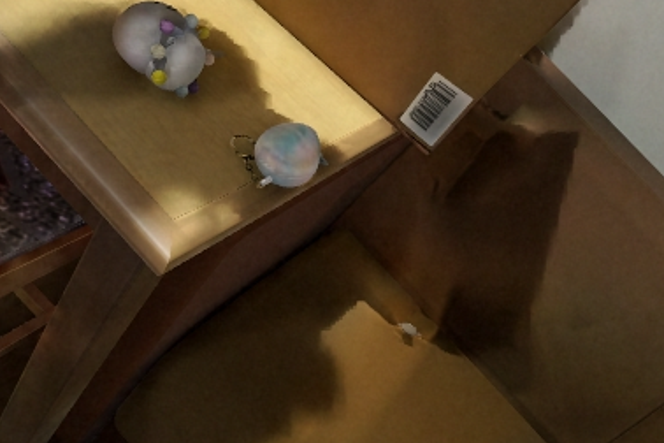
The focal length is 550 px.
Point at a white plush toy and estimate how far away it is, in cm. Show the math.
Pixel: (153, 43)
Edges: (142, 73), (189, 14)
Size in pixels = √((189 - 142)² + (73 - 14)²) = 75 px
Actual size ≈ 6.0 cm
Distance = focal length · actual size / size in pixels = 550 · 6.0 / 75 = 44.0 cm
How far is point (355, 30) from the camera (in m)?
0.615
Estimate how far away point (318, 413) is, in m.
0.705
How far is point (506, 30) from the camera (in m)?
0.562
